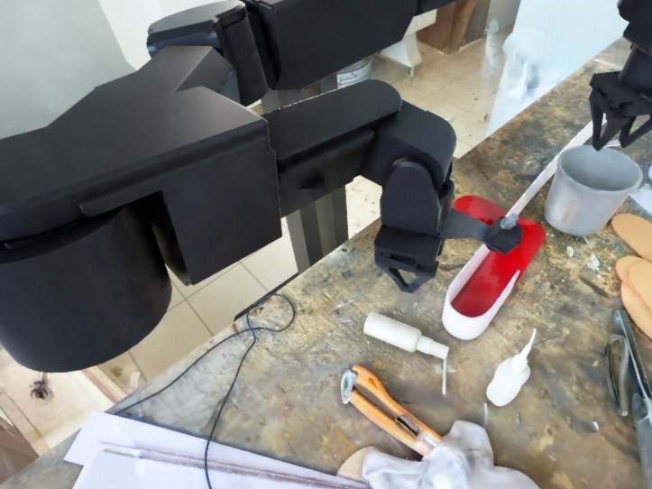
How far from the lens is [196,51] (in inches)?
16.31

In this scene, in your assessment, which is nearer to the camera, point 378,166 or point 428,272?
point 378,166

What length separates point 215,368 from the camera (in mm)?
572

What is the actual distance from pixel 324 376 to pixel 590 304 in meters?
0.404

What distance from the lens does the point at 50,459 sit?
1.677 feet

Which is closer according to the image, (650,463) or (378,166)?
(378,166)

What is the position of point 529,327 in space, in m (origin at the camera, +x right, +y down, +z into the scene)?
(0.293, 0.118, 0.571)

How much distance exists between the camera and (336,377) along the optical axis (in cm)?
54.8

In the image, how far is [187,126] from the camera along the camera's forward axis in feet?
0.772

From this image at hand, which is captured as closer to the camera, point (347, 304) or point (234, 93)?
point (234, 93)

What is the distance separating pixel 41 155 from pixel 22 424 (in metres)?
1.028

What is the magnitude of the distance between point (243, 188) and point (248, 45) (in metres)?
0.309

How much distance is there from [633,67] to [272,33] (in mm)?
447

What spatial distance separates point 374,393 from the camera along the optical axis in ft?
1.667

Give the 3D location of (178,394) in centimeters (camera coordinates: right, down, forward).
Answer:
(-20.2, 20.5, 55.1)

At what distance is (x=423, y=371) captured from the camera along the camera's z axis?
0.543 metres

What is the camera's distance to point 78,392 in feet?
3.219
